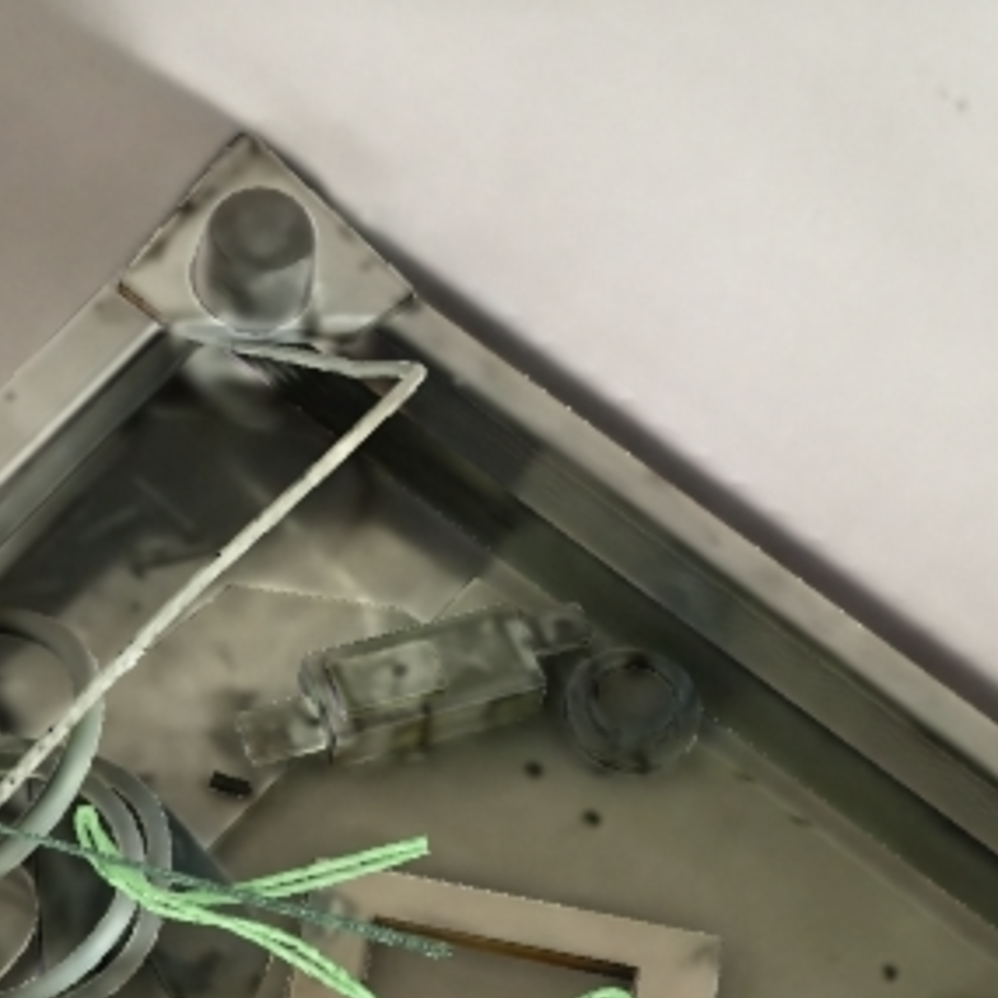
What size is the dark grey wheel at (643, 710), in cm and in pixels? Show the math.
Real size ~ 3.8 cm
Edges: (563, 710), (700, 710)
Apparent size = 700 - 563 = 137 px
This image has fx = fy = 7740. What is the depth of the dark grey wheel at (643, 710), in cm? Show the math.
Distance = focal length * real size / apparent size = 7740 * 3.8 / 137 = 214.7 cm
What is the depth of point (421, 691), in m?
2.119
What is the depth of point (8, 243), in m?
2.284
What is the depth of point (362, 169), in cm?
212.8
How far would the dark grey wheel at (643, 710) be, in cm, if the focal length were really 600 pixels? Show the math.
Distance = focal length * real size / apparent size = 600 * 3.8 / 137 = 16.6 cm
